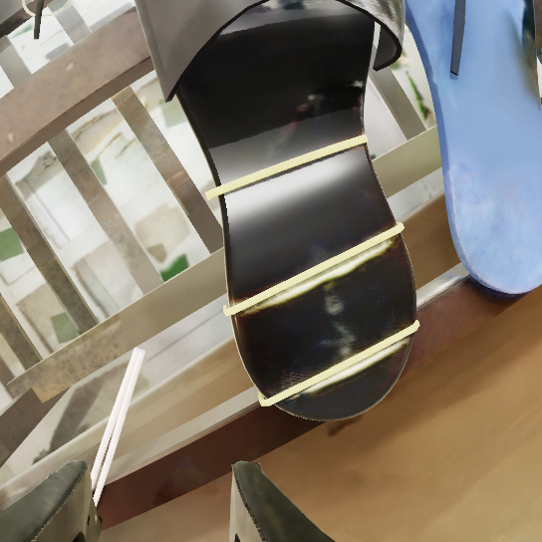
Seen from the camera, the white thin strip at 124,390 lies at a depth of 7 inches.
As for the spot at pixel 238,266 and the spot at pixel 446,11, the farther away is the spot at pixel 446,11.
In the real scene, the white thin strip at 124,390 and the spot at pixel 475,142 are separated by 7 inches, point to point.
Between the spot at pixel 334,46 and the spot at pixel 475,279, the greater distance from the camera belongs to the spot at pixel 475,279.
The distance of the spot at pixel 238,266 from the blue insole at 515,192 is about 5 inches.
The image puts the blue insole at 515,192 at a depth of 7 inches.
